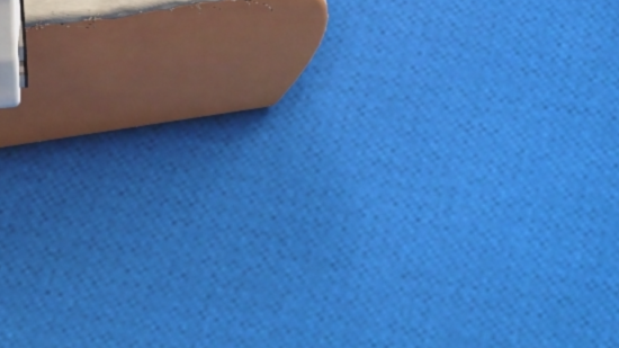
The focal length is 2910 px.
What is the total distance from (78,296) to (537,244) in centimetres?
7.8

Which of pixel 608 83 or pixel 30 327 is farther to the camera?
pixel 608 83

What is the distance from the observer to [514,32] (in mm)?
518

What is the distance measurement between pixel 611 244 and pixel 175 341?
0.076 meters

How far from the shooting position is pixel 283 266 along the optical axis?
0.486m

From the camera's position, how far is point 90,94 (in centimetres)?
48.8

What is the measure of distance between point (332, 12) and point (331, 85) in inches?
0.64

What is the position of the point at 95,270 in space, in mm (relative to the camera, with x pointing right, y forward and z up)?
(-36, 484, -16)

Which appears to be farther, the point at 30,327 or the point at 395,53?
the point at 395,53

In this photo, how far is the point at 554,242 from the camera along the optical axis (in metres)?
0.491

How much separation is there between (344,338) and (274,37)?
5.1 cm

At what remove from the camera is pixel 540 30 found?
518 millimetres

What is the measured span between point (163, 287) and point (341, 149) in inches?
1.65

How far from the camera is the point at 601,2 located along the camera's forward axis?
1.715ft

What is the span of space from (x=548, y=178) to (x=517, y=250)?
0.64 inches

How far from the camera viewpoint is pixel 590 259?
48.9 cm

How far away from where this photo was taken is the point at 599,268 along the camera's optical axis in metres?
0.488

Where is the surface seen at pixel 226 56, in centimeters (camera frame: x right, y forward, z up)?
(-1.4, 48.6, 2.0)

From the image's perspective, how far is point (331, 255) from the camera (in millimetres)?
488

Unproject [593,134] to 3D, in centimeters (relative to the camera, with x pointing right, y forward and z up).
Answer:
(4.9, 50.5, 0.7)
